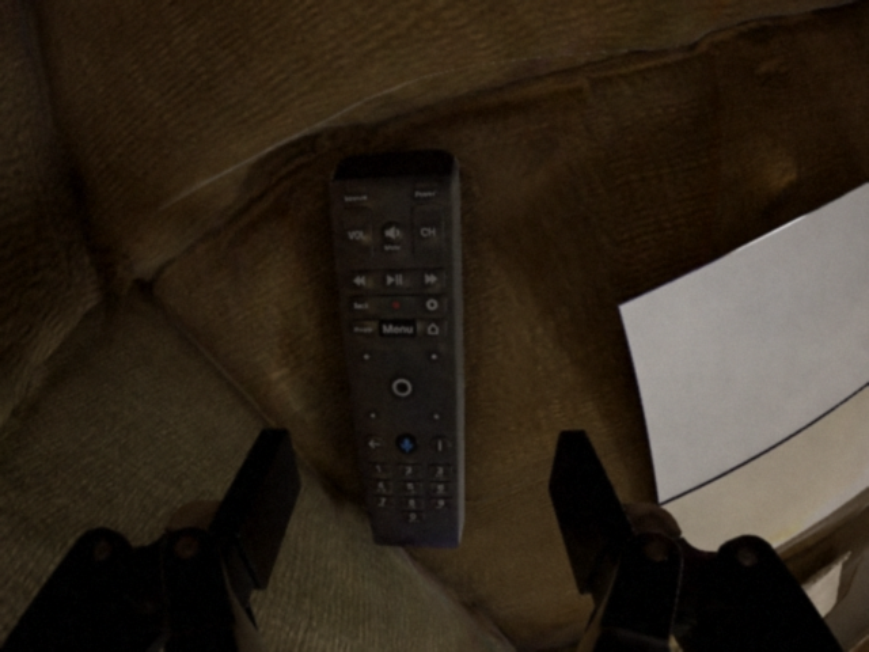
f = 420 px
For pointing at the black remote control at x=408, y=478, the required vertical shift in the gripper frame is down.
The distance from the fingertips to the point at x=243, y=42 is 15.0 cm.
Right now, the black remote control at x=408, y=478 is 7.3 cm from the gripper tips.
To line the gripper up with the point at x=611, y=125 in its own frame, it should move 7.4 cm right and 9.2 cm up.
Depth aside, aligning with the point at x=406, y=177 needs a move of 0.6 cm left and 6.8 cm up.
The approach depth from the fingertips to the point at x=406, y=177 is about 5.3 cm.
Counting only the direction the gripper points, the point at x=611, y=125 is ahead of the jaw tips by 7.4 cm.
